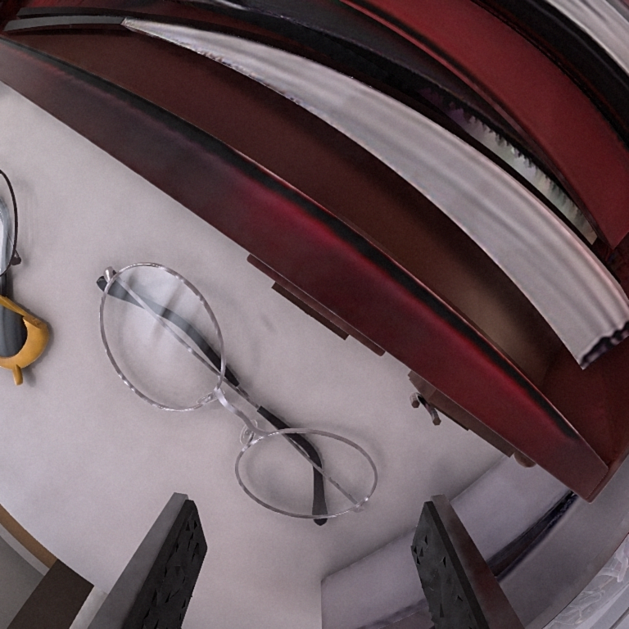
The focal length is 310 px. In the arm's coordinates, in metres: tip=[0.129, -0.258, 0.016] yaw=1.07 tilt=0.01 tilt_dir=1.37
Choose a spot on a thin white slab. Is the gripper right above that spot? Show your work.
Thin white slab: pixel (385, 126)
Spot straight below the gripper: (309, 473)
Offset right in the image: about 0.018 m
Offset up in the image: about 0.103 m
Image right, in the arm's axes = (cos(yaw), sin(yaw)) = (cos(1.07), sin(1.07)) = (0.480, 0.877)
Image up, in the arm's axes = (-sin(yaw), cos(yaw)) = (-0.877, 0.480)
Move = offset right * image right + offset up * image up = 0.018 * (0.480, 0.877) + 0.103 * (-0.877, 0.480) = (-0.082, 0.065) m
Target = tip + move = (0.129, -0.258) + (-0.082, 0.065) = (0.047, -0.193) m
Distance to move = sqrt((-0.082)^2 + 0.065^2) = 0.105 m
Lined up (within 0.02 m)? 0.105 >= 0.02, so no
